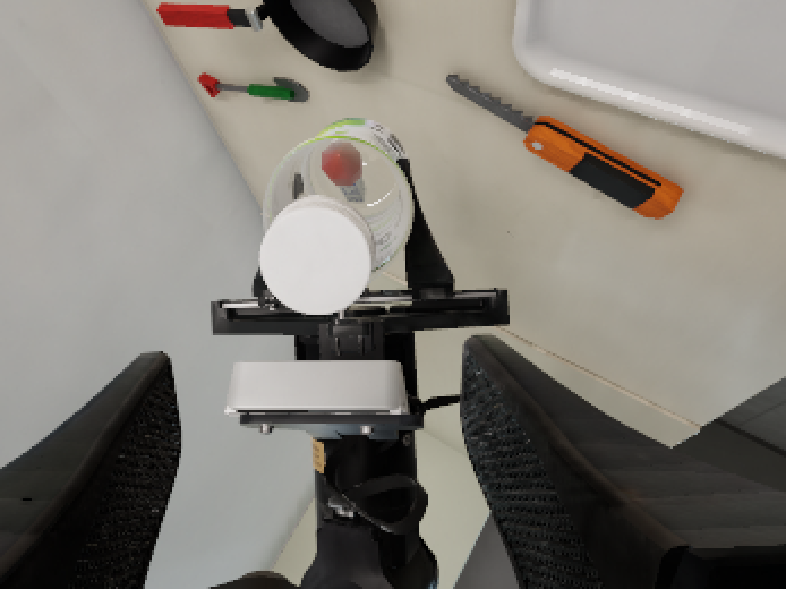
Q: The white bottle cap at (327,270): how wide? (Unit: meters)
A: 0.039 m.
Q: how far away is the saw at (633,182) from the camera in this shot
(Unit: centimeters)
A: 42.7 cm.
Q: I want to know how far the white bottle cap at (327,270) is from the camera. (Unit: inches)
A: 8.2 in.
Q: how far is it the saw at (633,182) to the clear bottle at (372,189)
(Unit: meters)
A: 0.277 m.
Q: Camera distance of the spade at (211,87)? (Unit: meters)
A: 0.712 m.
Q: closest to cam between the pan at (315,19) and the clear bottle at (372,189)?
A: The clear bottle.
